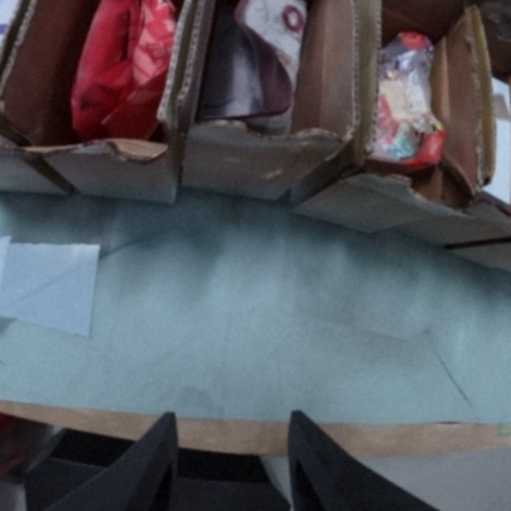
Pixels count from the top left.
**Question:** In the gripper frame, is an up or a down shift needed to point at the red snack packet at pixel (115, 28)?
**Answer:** Move the gripper up.

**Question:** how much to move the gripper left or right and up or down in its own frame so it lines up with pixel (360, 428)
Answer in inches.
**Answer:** Move 7.0 inches right and 9.9 inches down.

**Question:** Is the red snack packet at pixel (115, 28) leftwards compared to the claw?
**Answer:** yes

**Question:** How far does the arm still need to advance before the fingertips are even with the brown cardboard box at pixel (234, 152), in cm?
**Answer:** Estimated 20.6 centimetres.

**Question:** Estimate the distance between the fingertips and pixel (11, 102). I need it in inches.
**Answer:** My estimate: 9.3 inches.

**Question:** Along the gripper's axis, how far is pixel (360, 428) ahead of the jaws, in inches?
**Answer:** About 9.8 inches along the axis.

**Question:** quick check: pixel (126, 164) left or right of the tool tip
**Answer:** Hmm, left.

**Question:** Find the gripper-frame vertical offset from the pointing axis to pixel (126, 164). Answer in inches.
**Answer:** Move 2.6 inches up.

